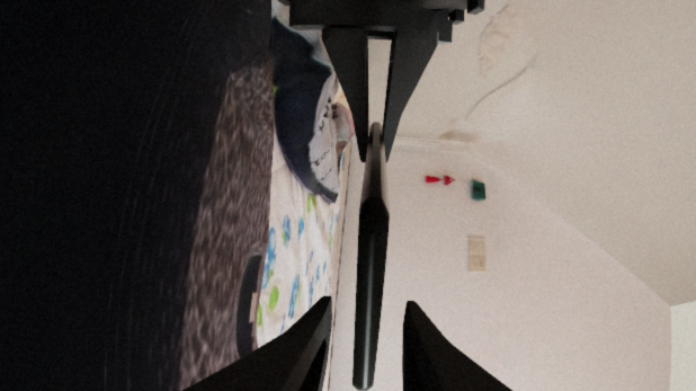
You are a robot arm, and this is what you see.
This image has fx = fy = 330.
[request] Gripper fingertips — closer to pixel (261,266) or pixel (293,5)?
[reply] It's pixel (293,5).
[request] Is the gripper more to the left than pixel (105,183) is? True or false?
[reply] false
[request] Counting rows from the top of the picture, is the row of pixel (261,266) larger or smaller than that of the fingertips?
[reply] The row number is smaller for pixel (261,266).
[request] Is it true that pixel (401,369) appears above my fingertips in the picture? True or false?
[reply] False.
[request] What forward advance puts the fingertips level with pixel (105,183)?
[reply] 1.1 inches along the approach axis.
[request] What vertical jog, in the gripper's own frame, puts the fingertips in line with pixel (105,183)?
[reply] I'd say 1.5 inches up.
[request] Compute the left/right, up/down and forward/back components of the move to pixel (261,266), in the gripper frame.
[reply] Go 5.8 inches left, 6.5 inches down and 9.8 inches forward.
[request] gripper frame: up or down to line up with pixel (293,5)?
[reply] In the gripper frame, the vertical direction toward pixel (293,5) is up.
